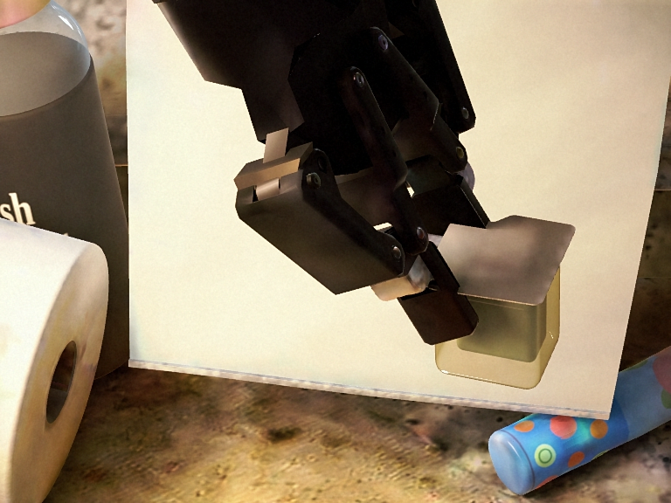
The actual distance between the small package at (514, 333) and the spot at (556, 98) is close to 208 millimeters.
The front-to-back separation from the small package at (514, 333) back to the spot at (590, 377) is 264 millimeters.
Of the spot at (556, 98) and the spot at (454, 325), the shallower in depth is the spot at (454, 325).
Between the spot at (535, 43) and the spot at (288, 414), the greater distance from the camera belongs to the spot at (288, 414).
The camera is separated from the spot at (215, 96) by 1038 millimeters.
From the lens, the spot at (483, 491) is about 1127 millimeters away.
